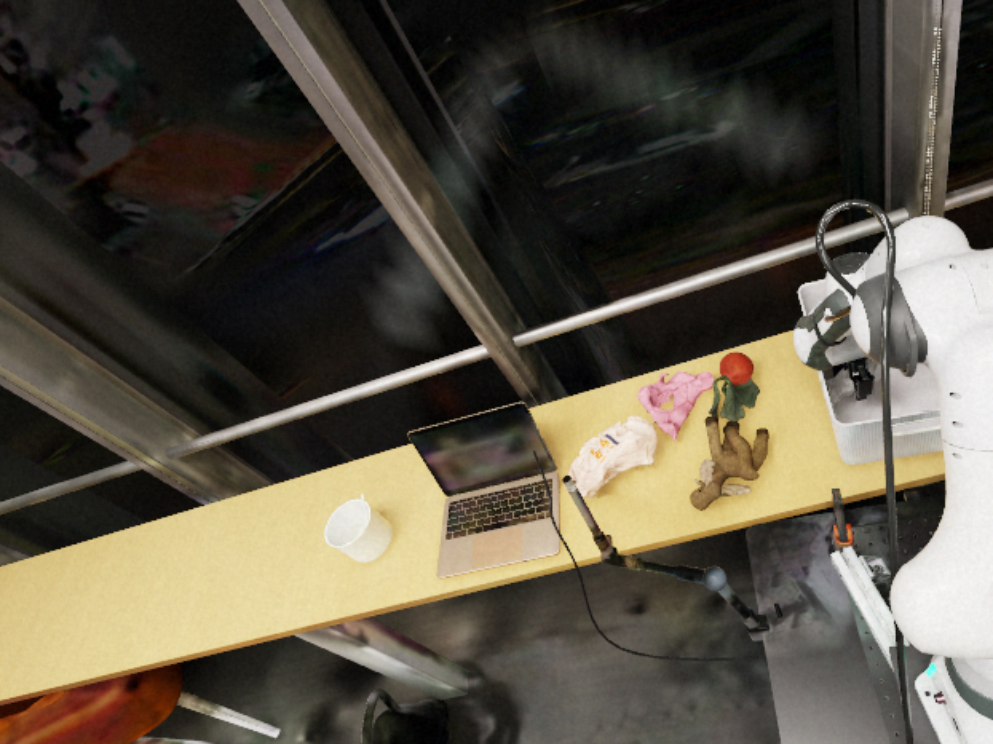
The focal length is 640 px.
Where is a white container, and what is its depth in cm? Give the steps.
Position in the image: (360, 538)
Edges: (332, 514), (385, 549)
Size in pixels = √((385 − 332)² + (549 − 514)²) = 64 px
True size ≈ 15.7 cm
Depth = focal length × true size ÷ size in pixels = 640 × 15.7 ÷ 64 = 157.0 cm
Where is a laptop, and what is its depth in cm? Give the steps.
Position in the image: (458, 455)
Edges: (474, 413), (506, 566)
Size in pixels = √((506 − 474)² + (566 − 413)²) = 156 px
True size ≈ 34.9 cm
Depth = focal length × true size ÷ size in pixels = 640 × 34.9 ÷ 156 = 143.2 cm
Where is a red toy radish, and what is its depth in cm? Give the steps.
Position in the image: (743, 387)
Edges: (727, 419), (745, 354)
Size in pixels = √((745 − 727)² + (419 − 354)²) = 67 px
True size ≈ 16.2 cm
Depth = focal length × true size ÷ size in pixels = 640 × 16.2 ÷ 67 = 154.7 cm
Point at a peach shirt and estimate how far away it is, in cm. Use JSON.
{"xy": [604, 466], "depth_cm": 138.8}
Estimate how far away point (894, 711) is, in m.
0.993
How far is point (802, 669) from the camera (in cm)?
108.3
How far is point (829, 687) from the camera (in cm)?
105.4
